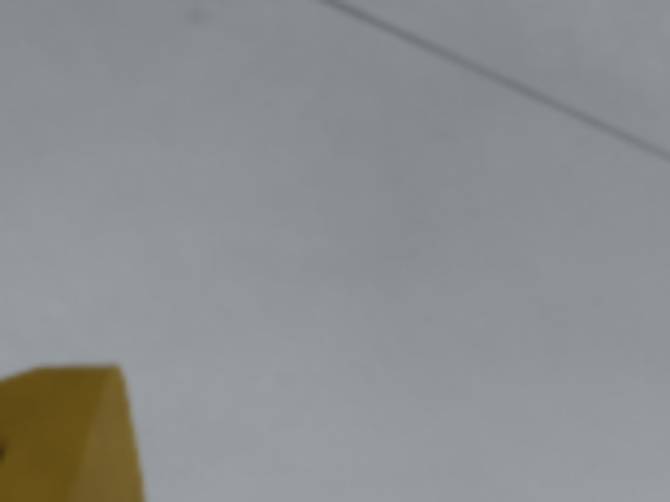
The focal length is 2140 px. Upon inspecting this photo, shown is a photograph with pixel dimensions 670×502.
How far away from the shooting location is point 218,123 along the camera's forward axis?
0.187 metres

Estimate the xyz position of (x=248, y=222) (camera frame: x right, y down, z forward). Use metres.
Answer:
(-0.008, -0.003, 0.195)

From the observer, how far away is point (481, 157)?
0.617 feet

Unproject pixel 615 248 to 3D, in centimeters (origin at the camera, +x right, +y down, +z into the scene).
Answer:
(2.6, 0.0, 19.6)

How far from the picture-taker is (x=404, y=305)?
203 millimetres

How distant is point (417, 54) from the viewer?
17.9 cm

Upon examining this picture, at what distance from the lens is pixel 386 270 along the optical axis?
199 millimetres

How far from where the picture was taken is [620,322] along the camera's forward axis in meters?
0.203

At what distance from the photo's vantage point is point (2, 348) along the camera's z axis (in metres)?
0.210

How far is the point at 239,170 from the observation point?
191 mm

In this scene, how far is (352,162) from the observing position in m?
0.189
